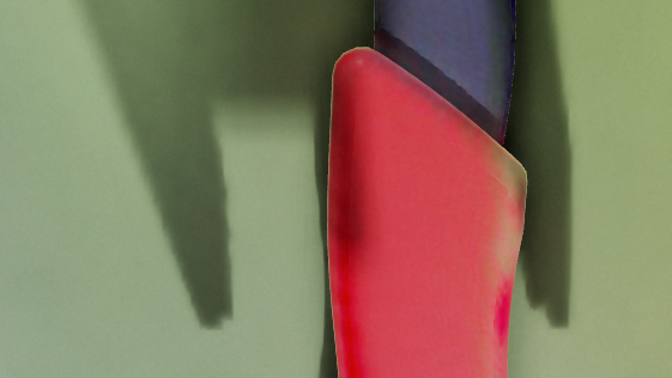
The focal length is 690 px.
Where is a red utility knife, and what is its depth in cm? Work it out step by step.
Pixel: (422, 346)
Opposite edges: (329, 140), (504, 141)
Apparent span = sqrt((504 - 329)**2 + (141 - 140)**2) = 175 px
True span ~ 2.7 cm
Distance from the camera = focal length * true span / apparent span = 690 * 2.7 / 175 = 10.6 cm
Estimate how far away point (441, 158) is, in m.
0.101
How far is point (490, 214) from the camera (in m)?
0.102
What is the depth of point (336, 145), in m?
0.101
